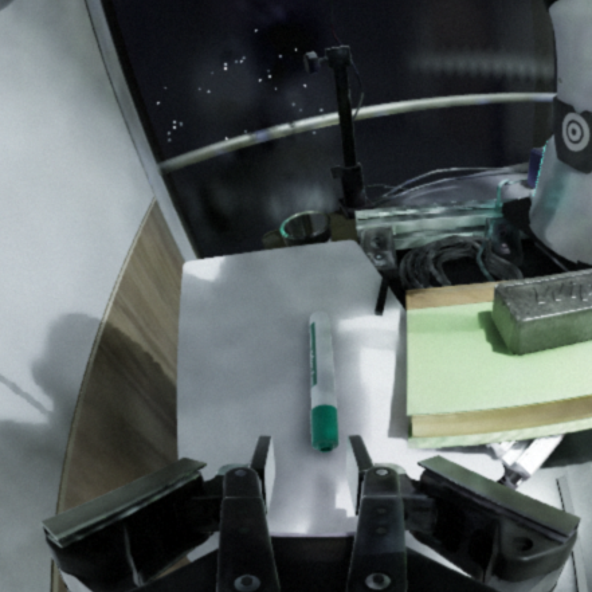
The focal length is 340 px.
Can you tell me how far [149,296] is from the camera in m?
0.620

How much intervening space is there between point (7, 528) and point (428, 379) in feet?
1.126

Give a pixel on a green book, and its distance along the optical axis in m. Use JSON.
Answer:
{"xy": [446, 353], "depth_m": 0.210}

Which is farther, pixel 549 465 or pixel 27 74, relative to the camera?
pixel 27 74

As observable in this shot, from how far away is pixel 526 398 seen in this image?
15.7 cm

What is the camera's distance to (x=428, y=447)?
18.7 centimetres

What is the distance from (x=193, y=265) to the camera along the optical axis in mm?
360

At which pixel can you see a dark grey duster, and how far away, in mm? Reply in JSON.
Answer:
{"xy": [553, 309], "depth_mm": 170}

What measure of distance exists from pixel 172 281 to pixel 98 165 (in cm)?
33.6

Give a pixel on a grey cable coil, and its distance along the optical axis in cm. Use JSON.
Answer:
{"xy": [497, 262], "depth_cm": 33.4}

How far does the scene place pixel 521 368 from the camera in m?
0.176

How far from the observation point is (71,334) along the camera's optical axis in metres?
0.350

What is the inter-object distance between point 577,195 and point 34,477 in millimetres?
553

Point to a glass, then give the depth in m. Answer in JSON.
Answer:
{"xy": [317, 220], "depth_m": 0.438}

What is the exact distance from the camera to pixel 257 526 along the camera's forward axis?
0.069 metres

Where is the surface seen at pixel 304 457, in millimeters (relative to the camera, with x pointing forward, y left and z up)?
(193, -4, -98)

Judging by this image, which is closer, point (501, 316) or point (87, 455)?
point (501, 316)

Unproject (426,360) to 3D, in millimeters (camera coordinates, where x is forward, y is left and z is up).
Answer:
(211, -86, -43)

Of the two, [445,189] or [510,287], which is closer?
[510,287]

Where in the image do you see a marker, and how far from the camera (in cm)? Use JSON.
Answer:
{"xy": [325, 372], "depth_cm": 22.3}

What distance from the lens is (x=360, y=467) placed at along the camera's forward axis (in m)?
0.113

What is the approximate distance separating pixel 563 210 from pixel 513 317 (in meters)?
0.163
